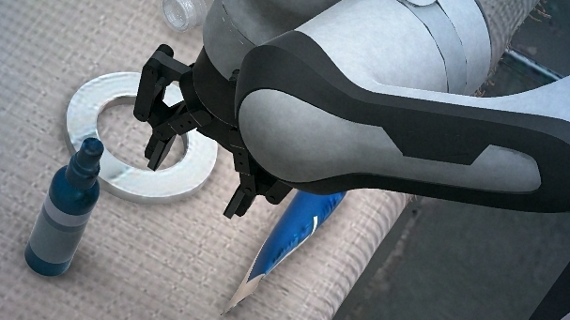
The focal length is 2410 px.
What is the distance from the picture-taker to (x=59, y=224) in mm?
1874

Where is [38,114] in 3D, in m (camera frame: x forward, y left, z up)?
(2.026, 0.207, 0.038)

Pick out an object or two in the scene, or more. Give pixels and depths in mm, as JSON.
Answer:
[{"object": "blue spray bottle", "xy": [62, 236], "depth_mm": 1884}, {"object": "clear bottle cap", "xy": [173, 8], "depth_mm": 2093}]

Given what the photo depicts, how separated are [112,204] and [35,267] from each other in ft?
0.334

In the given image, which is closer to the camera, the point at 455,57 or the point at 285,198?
the point at 455,57

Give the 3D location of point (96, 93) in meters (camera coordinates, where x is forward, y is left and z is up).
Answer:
(2.041, 0.160, 0.056)

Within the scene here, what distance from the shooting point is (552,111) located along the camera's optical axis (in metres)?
1.352

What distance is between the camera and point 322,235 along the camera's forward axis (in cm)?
204.1

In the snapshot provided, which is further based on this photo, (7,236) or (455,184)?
(7,236)

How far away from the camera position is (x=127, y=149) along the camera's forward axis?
2.032 metres

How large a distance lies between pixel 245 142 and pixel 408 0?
0.133 meters

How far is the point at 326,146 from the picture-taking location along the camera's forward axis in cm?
143.1

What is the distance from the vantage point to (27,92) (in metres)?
2.036

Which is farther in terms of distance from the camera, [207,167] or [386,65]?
[207,167]

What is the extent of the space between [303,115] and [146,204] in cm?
59.1

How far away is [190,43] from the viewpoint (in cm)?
212.2

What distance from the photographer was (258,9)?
1544 mm

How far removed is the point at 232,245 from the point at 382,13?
56.4cm
